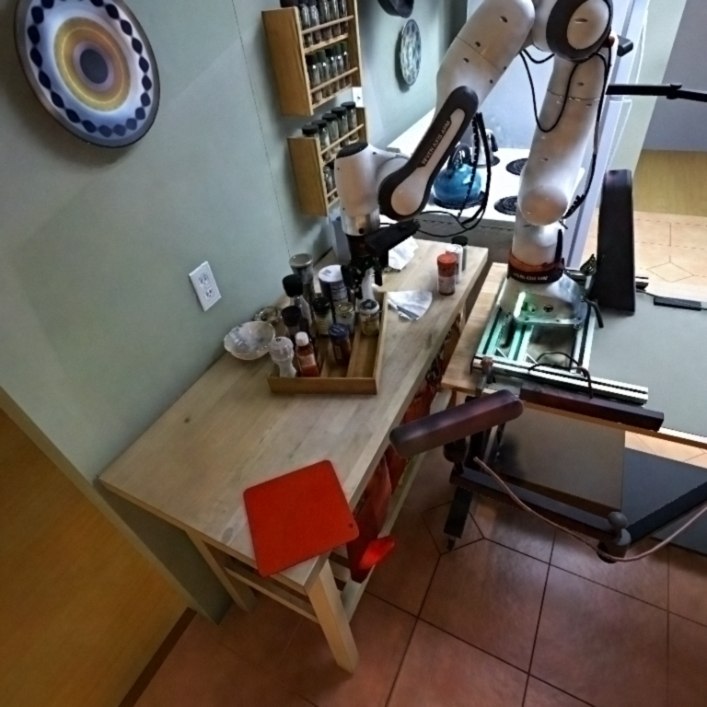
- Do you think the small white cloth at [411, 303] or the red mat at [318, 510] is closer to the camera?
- Between the red mat at [318, 510] and the small white cloth at [411, 303], the nearer to the camera turns out to be the red mat.
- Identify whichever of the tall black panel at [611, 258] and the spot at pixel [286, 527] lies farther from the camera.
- Of the tall black panel at [611, 258] and the spot at pixel [286, 527], the more distant from the viewpoint is the tall black panel at [611, 258].
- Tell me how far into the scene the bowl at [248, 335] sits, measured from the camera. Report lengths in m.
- Measured from the camera, the bowl at [248, 335] is 1.2 m away.
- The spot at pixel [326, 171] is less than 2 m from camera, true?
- Yes.
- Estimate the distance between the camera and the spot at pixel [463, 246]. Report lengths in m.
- From where the picture was taken, the spot at pixel [463, 246] is about 1.3 m away.
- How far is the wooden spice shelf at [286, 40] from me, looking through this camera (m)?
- Seen from the camera, the wooden spice shelf at [286, 40] lies at a depth of 1.1 m.
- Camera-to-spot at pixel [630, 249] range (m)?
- The z-distance from the camera to the spot at pixel [630, 249] is 1.1 m.
